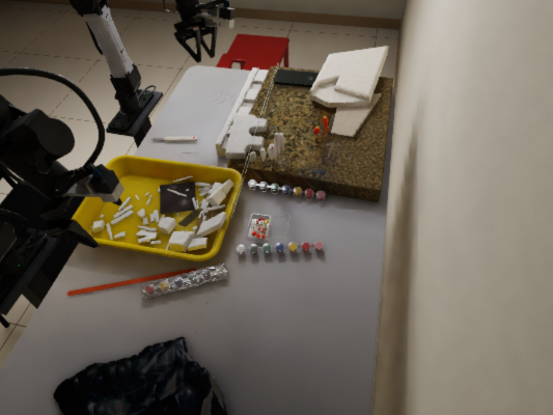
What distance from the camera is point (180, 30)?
1077 mm

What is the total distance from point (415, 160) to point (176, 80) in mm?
2065

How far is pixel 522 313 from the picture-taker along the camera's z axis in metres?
0.438

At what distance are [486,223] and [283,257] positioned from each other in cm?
53.2

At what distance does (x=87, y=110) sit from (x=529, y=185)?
2794mm

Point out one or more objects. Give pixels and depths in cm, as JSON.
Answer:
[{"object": "wrapped paint pot strip", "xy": [191, 279], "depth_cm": 98.1}, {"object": "yellow tray", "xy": [134, 172], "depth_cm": 122.6}, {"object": "white foam block", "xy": [333, 82], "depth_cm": 136.2}, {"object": "thin foam sheet", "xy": [353, 121], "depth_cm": 126.6}]

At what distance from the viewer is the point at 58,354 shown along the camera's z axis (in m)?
0.900

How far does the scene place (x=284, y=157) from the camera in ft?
3.917

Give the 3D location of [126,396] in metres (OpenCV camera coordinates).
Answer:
(-0.291, 0.367, 0.824)

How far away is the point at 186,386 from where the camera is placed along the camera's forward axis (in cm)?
81.6

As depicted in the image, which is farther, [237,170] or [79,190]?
[237,170]

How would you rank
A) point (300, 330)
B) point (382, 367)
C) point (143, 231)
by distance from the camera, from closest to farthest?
point (300, 330)
point (143, 231)
point (382, 367)

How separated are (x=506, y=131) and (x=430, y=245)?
0.417 m

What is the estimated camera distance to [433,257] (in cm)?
89.1

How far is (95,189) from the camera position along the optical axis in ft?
2.183

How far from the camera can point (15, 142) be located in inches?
24.23

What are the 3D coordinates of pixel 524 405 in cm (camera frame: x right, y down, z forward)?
(23.1, 18.4, 40.4)

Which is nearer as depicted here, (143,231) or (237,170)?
(143,231)
